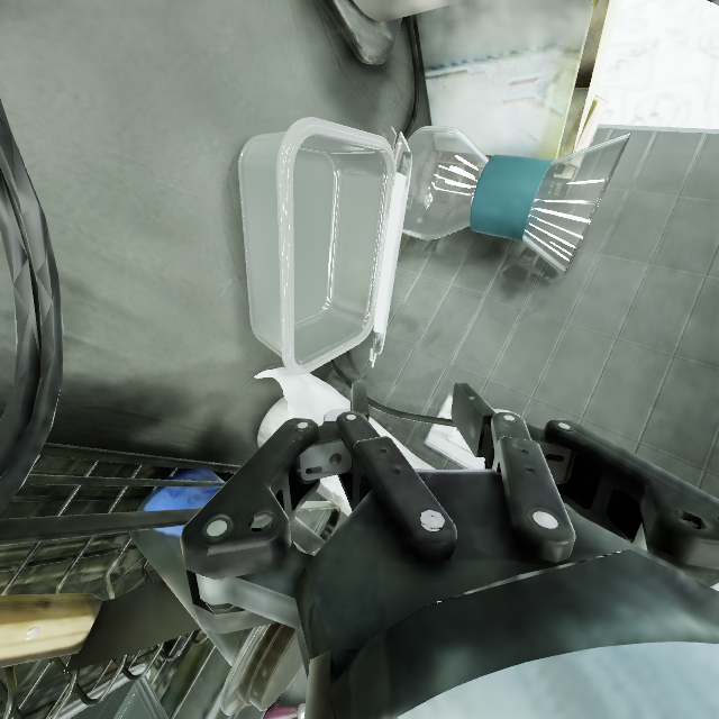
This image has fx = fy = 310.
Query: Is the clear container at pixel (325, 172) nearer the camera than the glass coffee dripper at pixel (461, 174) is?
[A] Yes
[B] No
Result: [A] Yes
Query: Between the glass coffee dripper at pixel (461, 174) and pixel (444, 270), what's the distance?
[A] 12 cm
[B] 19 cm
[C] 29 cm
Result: [A] 12 cm
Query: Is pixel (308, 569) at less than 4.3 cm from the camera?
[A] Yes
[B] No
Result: [B] No
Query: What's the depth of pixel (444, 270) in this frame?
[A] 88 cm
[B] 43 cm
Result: [B] 43 cm
